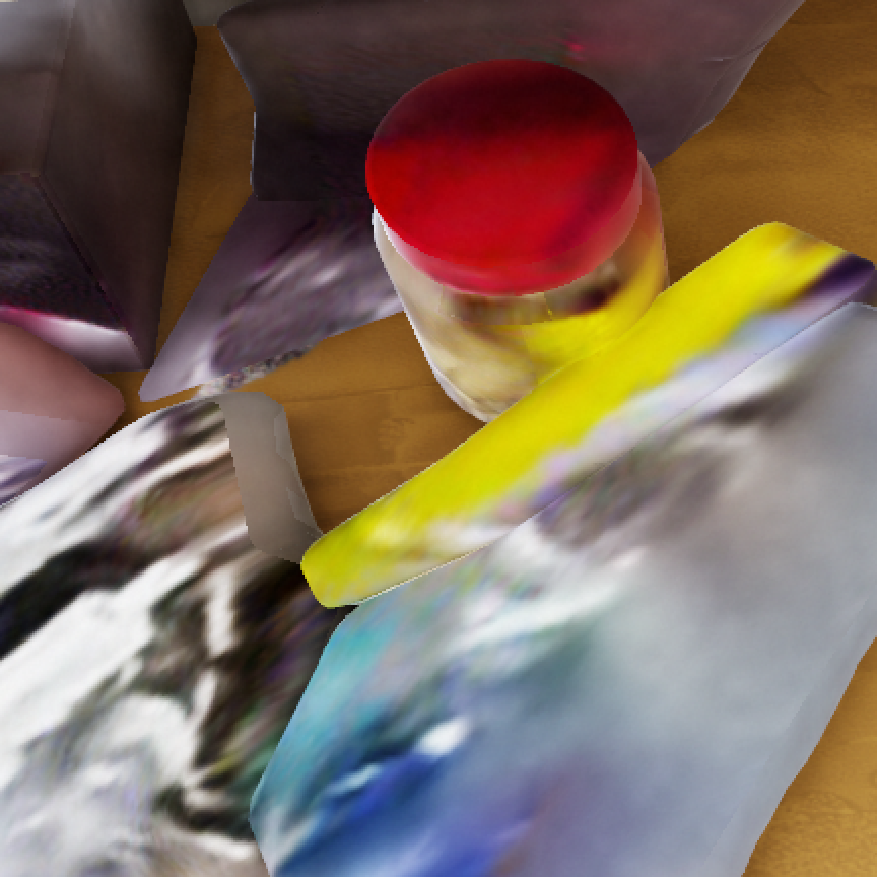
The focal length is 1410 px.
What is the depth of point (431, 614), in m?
0.560
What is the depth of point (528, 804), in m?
0.520
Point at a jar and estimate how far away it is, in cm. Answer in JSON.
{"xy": [514, 271], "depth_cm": 55.4}
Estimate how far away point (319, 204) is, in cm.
75.0
